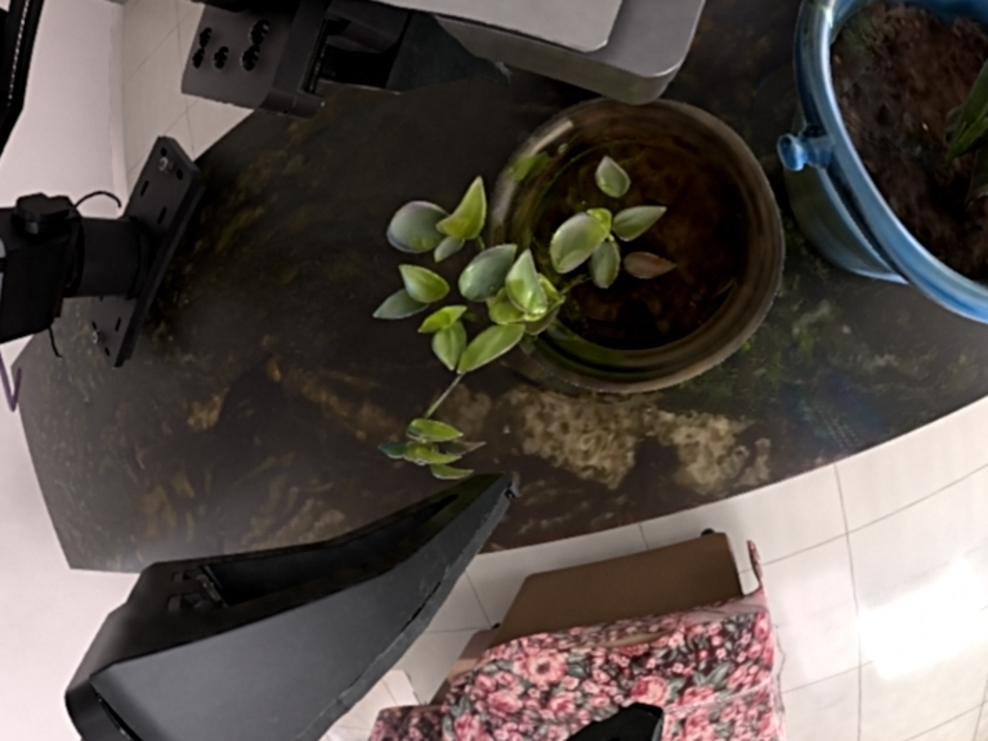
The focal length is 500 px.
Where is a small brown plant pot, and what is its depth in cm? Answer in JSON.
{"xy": [594, 255], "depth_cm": 17.3}
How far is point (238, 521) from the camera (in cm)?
35.5
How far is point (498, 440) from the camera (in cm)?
27.6
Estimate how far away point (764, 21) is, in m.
0.206
